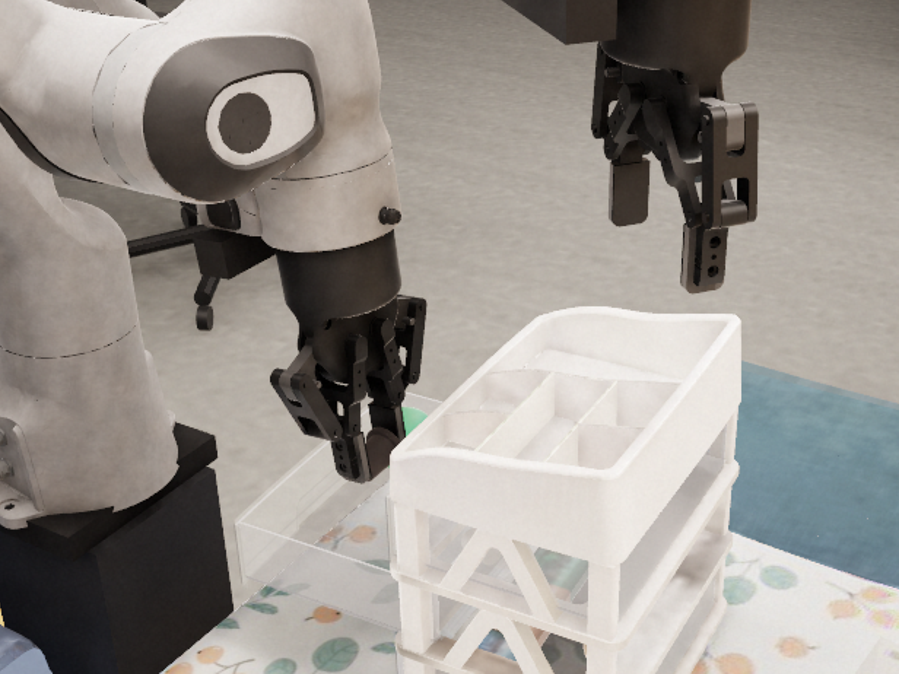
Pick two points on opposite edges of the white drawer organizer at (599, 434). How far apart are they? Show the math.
True size: about 32.5 cm
Opposite edges: (265, 490), (731, 490)
Size in pixels = 731 - 265 = 466 px
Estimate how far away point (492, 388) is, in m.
0.895
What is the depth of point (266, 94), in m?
0.703
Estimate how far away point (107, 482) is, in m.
1.072
